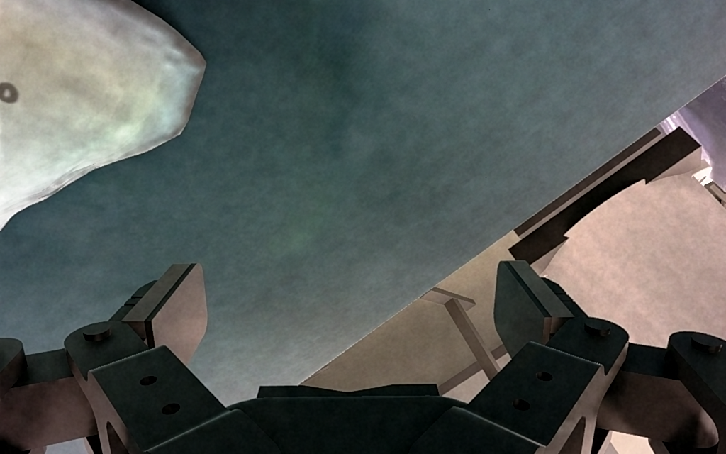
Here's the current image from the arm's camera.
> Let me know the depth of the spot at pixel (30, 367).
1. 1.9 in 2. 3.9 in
2. 3.9 in
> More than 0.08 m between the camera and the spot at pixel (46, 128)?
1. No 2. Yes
2. Yes
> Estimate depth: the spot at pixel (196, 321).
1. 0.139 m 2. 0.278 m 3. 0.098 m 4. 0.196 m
1. 0.139 m
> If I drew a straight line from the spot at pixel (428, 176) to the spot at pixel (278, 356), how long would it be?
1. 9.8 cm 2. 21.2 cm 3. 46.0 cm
2. 21.2 cm
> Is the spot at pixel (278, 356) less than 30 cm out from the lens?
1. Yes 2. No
2. No
